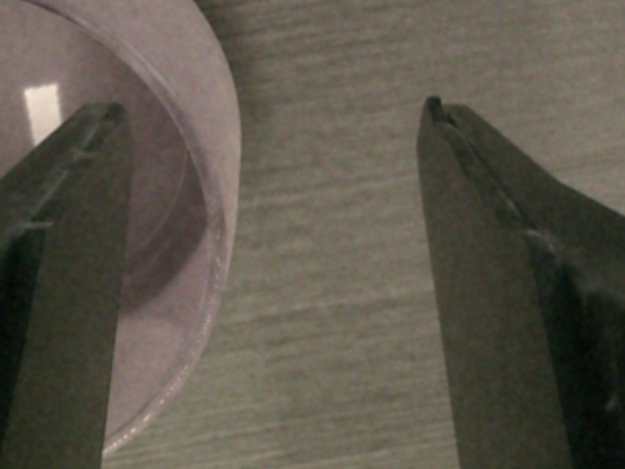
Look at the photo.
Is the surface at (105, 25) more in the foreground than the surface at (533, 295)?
No

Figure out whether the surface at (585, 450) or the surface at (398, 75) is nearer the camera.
The surface at (585, 450)

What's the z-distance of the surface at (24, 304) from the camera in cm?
~9.4 cm

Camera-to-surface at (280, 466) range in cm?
~28.6 cm

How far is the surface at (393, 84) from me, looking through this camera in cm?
~25.7 cm

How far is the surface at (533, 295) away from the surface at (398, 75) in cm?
~17.0 cm

